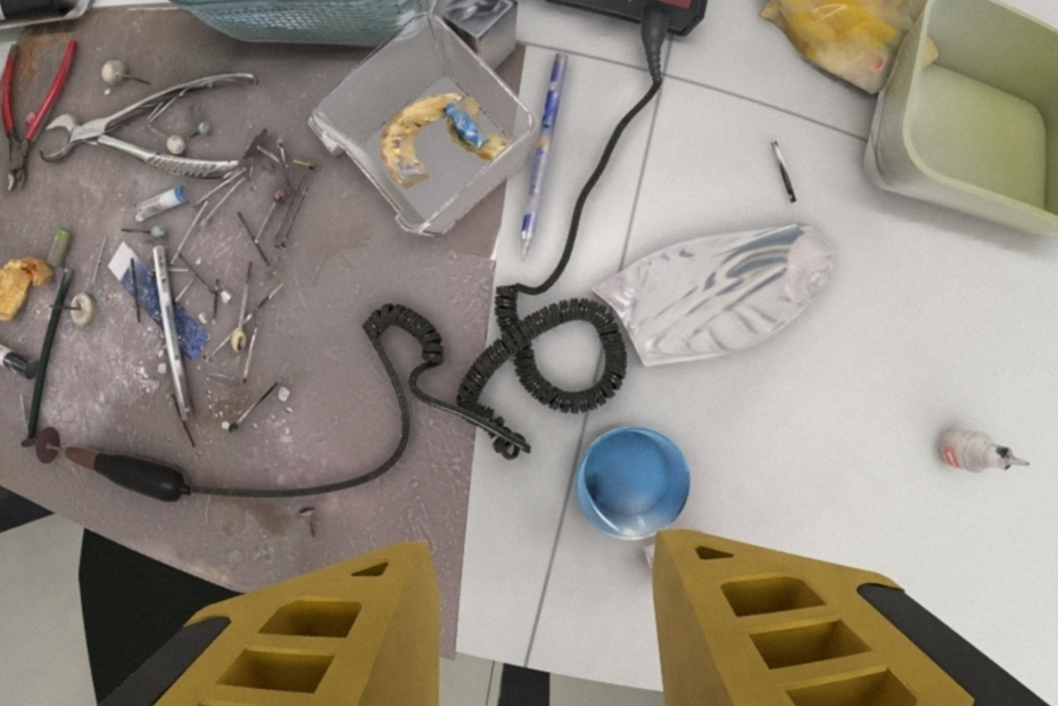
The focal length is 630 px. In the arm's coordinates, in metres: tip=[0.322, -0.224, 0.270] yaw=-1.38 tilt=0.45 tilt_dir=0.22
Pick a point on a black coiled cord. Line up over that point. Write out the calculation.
Black coiled cord: pixel (492, 360)
Spot straight below the gripper: (551, 404)
Error right in the image ≈ -0.032 m
Error up in the image ≈ 0.026 m
Image right, in the arm's axes = (cos(yaw), sin(yaw)) = (cos(-1.38), sin(-1.38)) = (0.190, -0.982)
Image up, in the arm's axes = (-sin(yaw), cos(yaw)) = (0.982, 0.190)
Move = error right * image right + error up * image up = -0.032 * (0.190, -0.982) + 0.026 * (0.982, 0.190) = (0.019, 0.036) m
Goal = tip + move = (0.322, -0.224) + (0.019, 0.036) = (0.341, -0.188) m
Distance to move = sqrt(0.019^2 + 0.036^2) = 0.041 m
Lined up to begin with (within 0.02 m)? 0.041 >= 0.02, so no
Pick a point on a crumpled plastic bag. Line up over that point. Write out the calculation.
Crumpled plastic bag: pixel (693, 279)
Spot straight below the gripper: (551, 404)
Error right in the image ≈ 0.080 m
Error up in the image ≈ 0.066 m
Image right, in the arm's axes = (cos(yaw), sin(yaw)) = (cos(-1.38), sin(-1.38)) = (0.190, -0.982)
Image up, in the arm's axes = (-sin(yaw), cos(yaw)) = (0.982, 0.190)
Move = error right * image right + error up * image up = 0.080 * (0.190, -0.982) + 0.066 * (0.982, 0.190) = (0.080, -0.066) m
Goal = tip + move = (0.322, -0.224) + (0.080, -0.066) = (0.402, -0.290) m
Distance to move = sqrt(0.080^2 + (-0.066)^2) = 0.104 m
Lined up to begin with (within 0.02 m)? 0.104 >= 0.02, so no
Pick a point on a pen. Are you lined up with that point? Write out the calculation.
Pen: pixel (544, 142)
Spot straight below the gripper: (551, 404)
Error right in the image ≈ 0.002 m
Error up in the image ≈ 0.151 m
Image right, in the arm's axes = (cos(yaw), sin(yaw)) = (cos(-1.38), sin(-1.38)) = (0.190, -0.982)
Image up, in the arm's axes = (-sin(yaw), cos(yaw)) = (0.982, 0.190)
Move = error right * image right + error up * image up = 0.002 * (0.190, -0.982) + 0.151 * (0.982, 0.190) = (0.149, 0.027) m
Goal = tip + move = (0.322, -0.224) + (0.149, 0.027) = (0.471, -0.197) m
Distance to move = sqrt(0.149^2 + 0.027^2) = 0.151 m
Lined up (within 0.02 m)? 0.151 >= 0.02, so no
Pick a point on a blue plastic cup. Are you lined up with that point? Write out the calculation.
Blue plastic cup: pixel (633, 494)
Spot straight below the gripper: (551, 404)
Error right in the image ≈ 0.044 m
Error up in the image ≈ -0.055 m
Image right, in the arm's axes = (cos(yaw), sin(yaw)) = (cos(-1.38), sin(-1.38)) = (0.190, -0.982)
Image up, in the arm's axes = (-sin(yaw), cos(yaw)) = (0.982, 0.190)
Move = error right * image right + error up * image up = 0.044 * (0.190, -0.982) + (-0.055) * (0.982, 0.190) = (-0.046, -0.054) m
Goal = tip + move = (0.322, -0.224) + (-0.046, -0.054) = (0.276, -0.278) m
Distance to move = sqrt((-0.046)^2 + (-0.054)^2) = 0.071 m
Lined up (within 0.02 m)? 0.071 >= 0.02, so no
